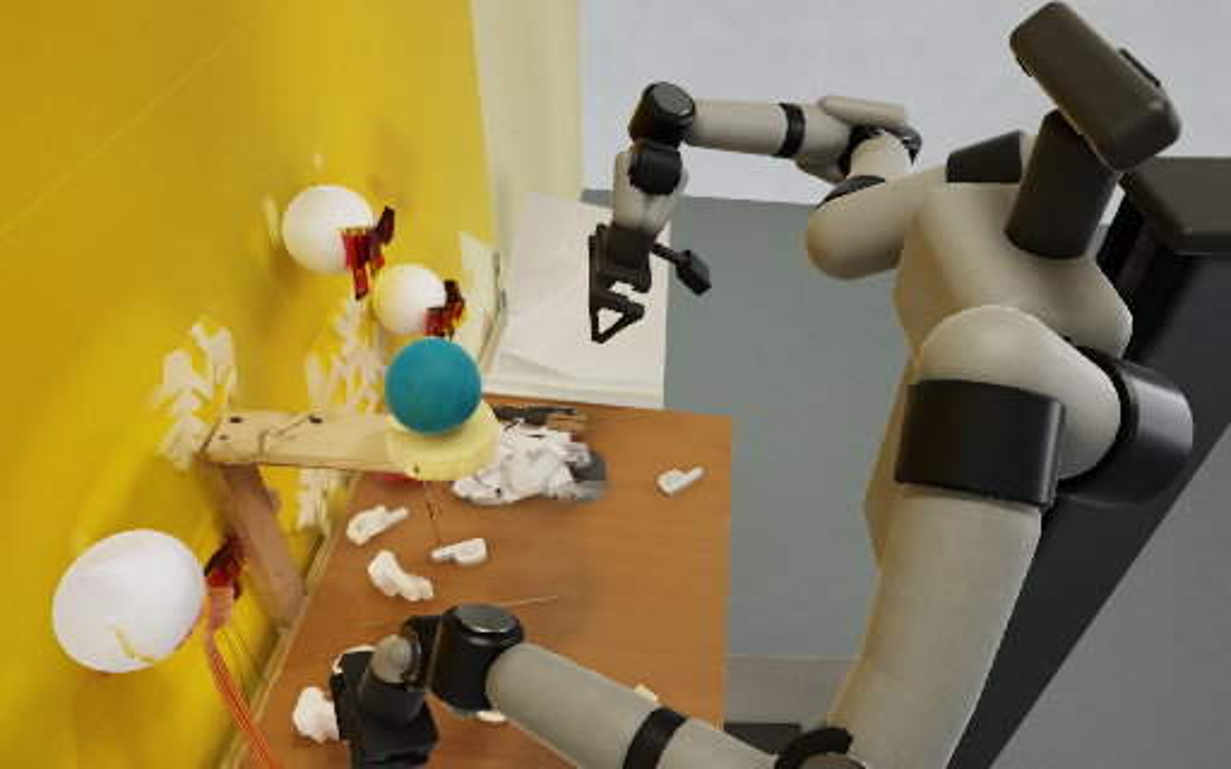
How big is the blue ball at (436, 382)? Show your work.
True span ≈ 8.1 cm
Edge pixels: (397, 422), (466, 353)
Span in the image = √((466 − 397)² + (422 − 353)²) = 98 px
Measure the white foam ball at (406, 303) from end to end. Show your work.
True span ≈ 9.8 cm
Edge pixels: (393, 331), (425, 267)
Span in the image = √((425 − 393)² + (331 − 267)²) = 72 px
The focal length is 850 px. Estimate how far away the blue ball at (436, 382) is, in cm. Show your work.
Distance = focal length × true span ÷ span in the image = 850 × 8.1 ÷ 98 = 70.3 cm
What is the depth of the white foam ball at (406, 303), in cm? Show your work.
Distance = focal length × true span ÷ span in the image = 850 × 9.8 ÷ 72 = 115.7 cm
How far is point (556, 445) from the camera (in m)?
1.122
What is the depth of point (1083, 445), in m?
0.500
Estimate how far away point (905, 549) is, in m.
0.487
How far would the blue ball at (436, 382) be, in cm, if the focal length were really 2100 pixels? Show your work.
Distance = focal length × true span ÷ span in the image = 2100 × 8.1 ÷ 98 = 173.6 cm
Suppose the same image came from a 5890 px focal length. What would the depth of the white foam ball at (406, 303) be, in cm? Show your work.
Distance = focal length × true span ÷ span in the image = 5890 × 9.8 ÷ 72 = 801.7 cm
